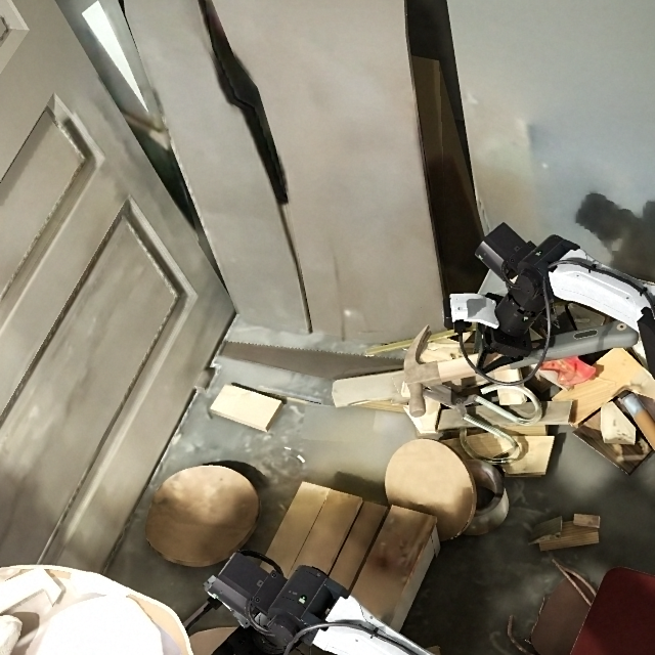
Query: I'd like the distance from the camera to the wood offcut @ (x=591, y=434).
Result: 3.07 m
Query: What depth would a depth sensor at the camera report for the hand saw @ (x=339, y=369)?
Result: 3.25 m
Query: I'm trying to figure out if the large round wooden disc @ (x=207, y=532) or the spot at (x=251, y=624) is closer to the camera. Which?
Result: the spot at (x=251, y=624)
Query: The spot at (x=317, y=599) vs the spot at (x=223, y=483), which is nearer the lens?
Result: the spot at (x=317, y=599)
